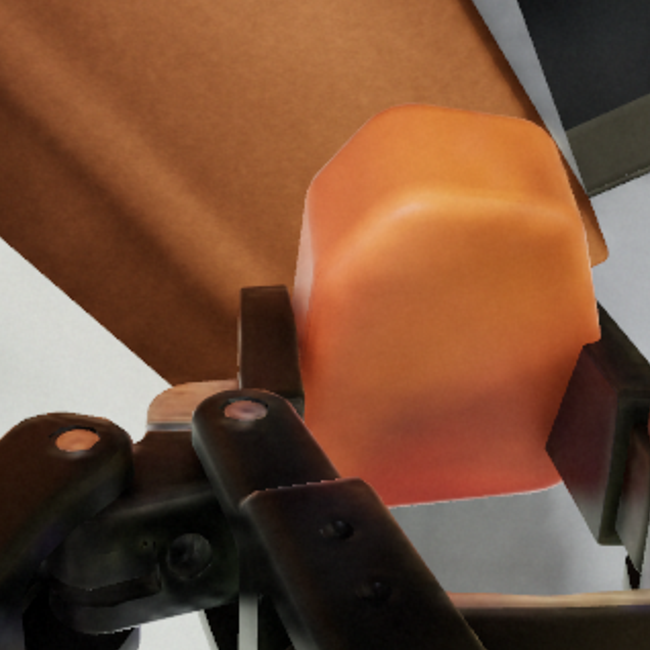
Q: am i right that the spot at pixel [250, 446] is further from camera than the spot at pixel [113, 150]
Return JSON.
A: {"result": false}
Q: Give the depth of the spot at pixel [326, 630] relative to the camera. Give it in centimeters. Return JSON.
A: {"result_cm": 8.6}
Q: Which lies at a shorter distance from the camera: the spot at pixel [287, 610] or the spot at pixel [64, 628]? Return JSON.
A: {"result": "spot at pixel [287, 610]"}
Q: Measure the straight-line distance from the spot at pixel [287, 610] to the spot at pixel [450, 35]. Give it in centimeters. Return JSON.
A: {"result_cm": 34.6}
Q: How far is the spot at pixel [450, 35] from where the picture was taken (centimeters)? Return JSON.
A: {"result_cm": 41.1}
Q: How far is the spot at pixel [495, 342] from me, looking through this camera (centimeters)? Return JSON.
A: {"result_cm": 15.0}
